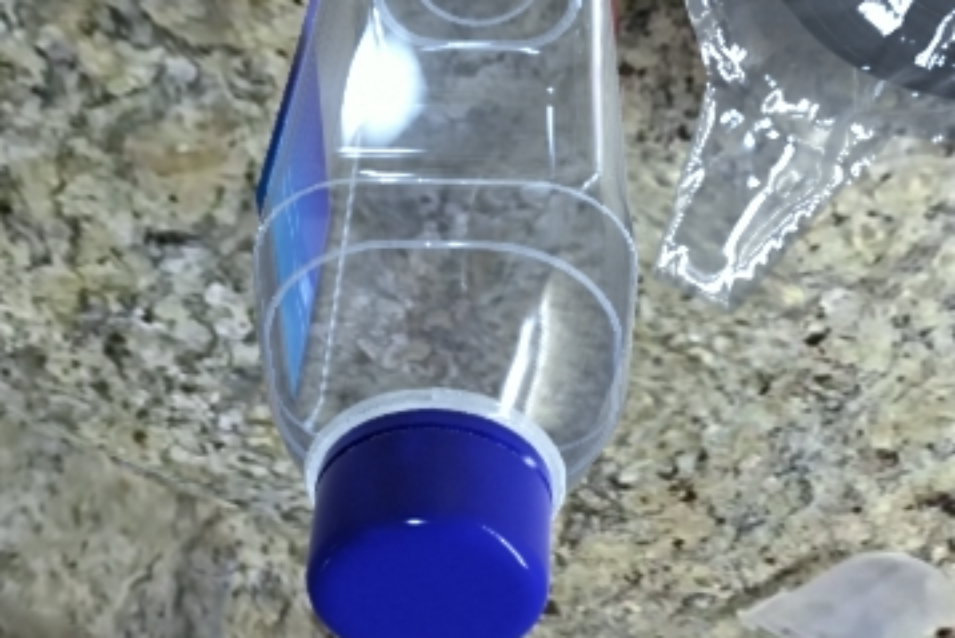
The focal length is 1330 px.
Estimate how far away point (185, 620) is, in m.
0.39
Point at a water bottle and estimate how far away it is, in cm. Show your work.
Position in the image: (478, 142)
Edge pixels: (261, 177), (626, 187)
Apparent size = √((626 - 261)² + (187 - 177)²) = 365 px
Physical size ≈ 5.5 cm
Distance from the camera = focal length × physical size / apparent size = 1330 × 5.5 / 365 = 20.0 cm
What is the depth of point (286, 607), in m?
0.41
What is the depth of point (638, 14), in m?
0.32
